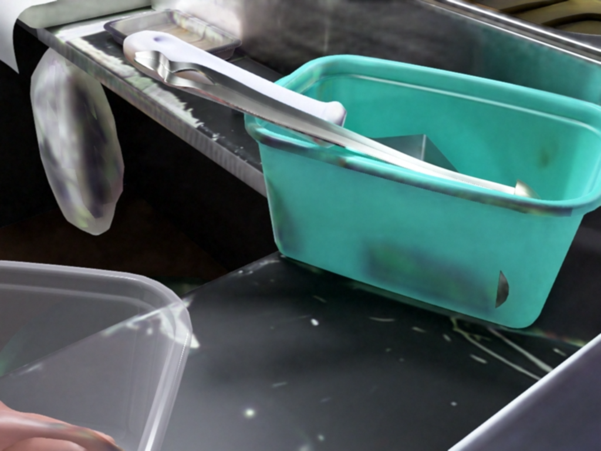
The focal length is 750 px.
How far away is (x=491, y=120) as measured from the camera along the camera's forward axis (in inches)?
18.56

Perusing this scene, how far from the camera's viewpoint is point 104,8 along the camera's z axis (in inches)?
33.05

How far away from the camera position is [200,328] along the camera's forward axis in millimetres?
418

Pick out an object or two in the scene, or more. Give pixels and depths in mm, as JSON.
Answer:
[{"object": "raw meat strip", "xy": [10, 427], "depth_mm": 305}, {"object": "metal kitchen utensil", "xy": [296, 121], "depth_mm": 378}]

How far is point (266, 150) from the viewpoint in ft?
1.371

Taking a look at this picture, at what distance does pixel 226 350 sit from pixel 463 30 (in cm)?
28.4

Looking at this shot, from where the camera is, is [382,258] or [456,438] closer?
[456,438]

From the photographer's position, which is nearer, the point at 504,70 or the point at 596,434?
the point at 596,434

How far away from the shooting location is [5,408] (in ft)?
1.066

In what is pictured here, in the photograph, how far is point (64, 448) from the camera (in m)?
0.302

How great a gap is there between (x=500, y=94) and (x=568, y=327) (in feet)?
0.487

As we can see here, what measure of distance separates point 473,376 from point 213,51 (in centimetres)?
44.4

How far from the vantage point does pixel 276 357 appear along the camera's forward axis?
39.9 centimetres

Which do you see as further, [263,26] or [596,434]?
[263,26]

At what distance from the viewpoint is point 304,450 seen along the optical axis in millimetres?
350

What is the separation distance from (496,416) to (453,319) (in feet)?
0.713

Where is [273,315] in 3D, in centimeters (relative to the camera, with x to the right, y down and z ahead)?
(-1.5, 5.1, 42.8)

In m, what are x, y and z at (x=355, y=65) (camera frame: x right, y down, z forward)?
(0.037, -0.107, 0.498)
